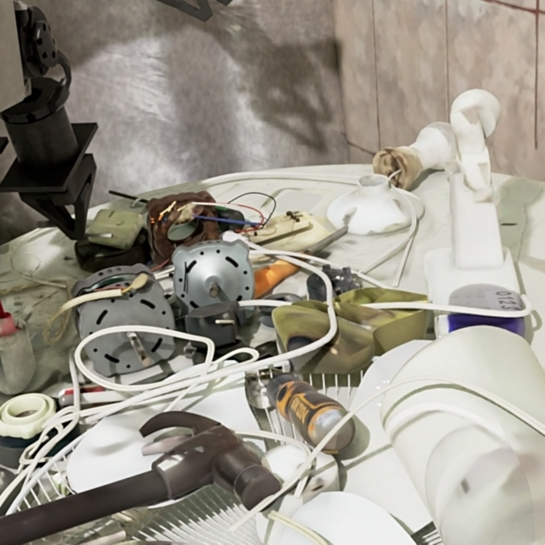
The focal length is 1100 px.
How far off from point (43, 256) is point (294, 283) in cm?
32.2

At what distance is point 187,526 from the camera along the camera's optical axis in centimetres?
82.5

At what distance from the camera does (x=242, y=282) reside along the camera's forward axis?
3.570 ft

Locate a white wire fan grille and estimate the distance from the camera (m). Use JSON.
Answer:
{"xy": [33, 482], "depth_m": 0.801}

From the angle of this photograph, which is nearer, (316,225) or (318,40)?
(316,225)

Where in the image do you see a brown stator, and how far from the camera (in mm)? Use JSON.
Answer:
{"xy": [187, 202], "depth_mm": 1205}

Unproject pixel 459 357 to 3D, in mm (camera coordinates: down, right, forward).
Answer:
(57, 126, 738)

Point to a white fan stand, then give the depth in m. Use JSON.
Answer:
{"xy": [464, 299], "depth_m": 1.009}

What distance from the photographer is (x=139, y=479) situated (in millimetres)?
755

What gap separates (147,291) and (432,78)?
812mm

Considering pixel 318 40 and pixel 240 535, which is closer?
pixel 240 535

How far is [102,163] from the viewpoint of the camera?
1.603 metres

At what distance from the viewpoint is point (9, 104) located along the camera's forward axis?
0.881 m

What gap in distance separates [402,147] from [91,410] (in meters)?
0.614

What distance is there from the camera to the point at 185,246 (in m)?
1.099

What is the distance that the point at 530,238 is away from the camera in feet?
3.943

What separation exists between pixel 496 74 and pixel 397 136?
0.314 m

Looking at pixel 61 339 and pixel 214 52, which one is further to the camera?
pixel 214 52

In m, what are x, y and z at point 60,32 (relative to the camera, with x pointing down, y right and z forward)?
(-0.330, -0.292, 1.511)

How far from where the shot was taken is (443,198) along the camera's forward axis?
131.8 cm
